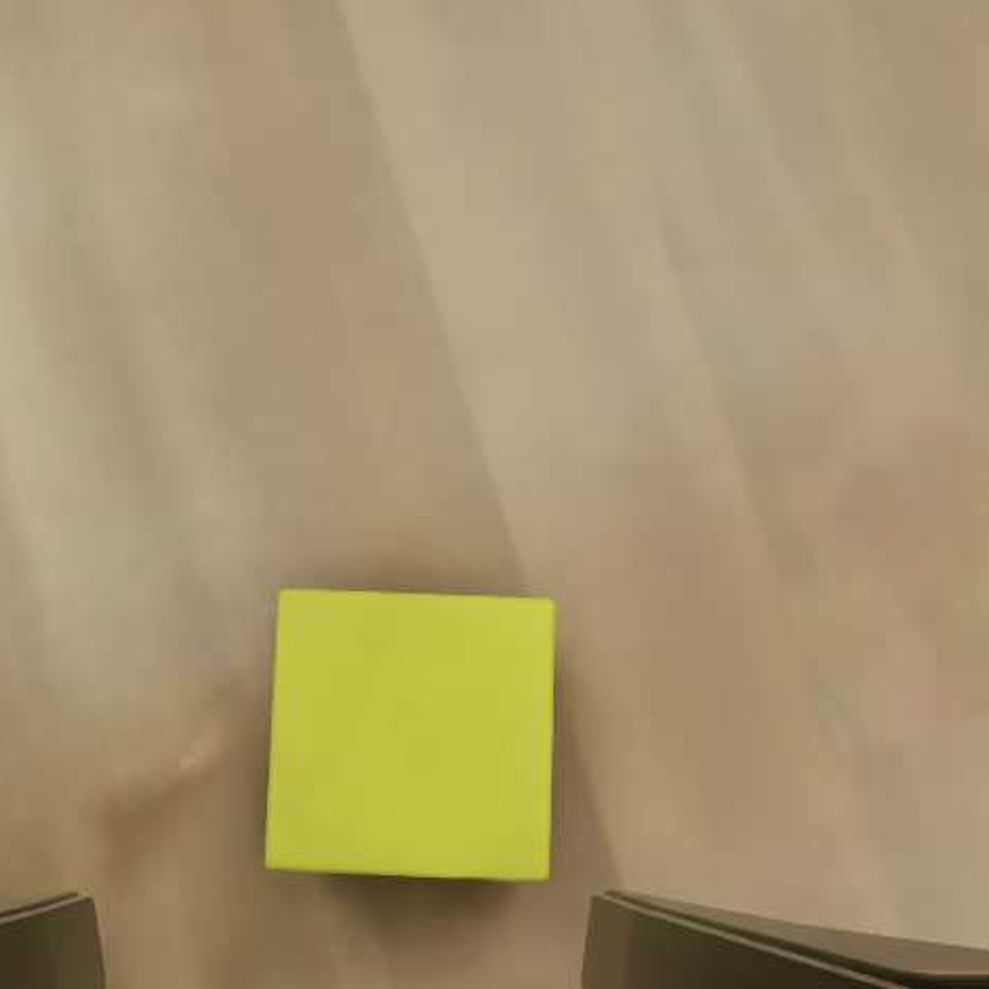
Operator: Width of the small yellow cube at (388, 788) greater than 4.6 centimeters? (yes/no)
Robot: No
Operator: What's the camera's distance to the small yellow cube at (388, 788)?
Robot: About 12.0 centimeters from the camera.
